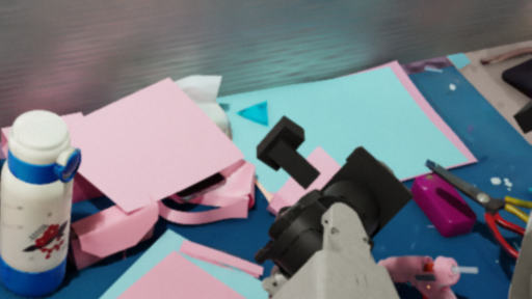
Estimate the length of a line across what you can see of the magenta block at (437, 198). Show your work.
Actual span ≈ 9.2 cm
Edge pixels: (420, 176), (465, 233)
Span in the image = √((465 − 420)² + (233 − 176)²) = 73 px
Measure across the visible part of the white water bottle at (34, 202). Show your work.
Actual span ≈ 7.2 cm
Edge pixels: (0, 198), (70, 208)
Span in the image = √((70 − 0)² + (208 − 198)²) = 71 px
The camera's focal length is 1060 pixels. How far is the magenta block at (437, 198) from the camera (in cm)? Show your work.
Distance = focal length × actual span ÷ span in the image = 1060 × 9.2 ÷ 73 = 133.6 cm
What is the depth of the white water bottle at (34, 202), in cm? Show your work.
Distance = focal length × actual span ÷ span in the image = 1060 × 7.2 ÷ 71 = 107.5 cm
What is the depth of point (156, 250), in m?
1.239
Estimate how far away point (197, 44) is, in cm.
137.0
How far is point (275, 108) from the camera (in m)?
1.462
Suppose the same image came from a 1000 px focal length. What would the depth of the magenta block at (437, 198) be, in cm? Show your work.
Distance = focal length × actual span ÷ span in the image = 1000 × 9.2 ÷ 73 = 126.0 cm
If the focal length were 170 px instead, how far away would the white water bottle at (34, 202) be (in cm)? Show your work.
Distance = focal length × actual span ÷ span in the image = 170 × 7.2 ÷ 71 = 17.2 cm
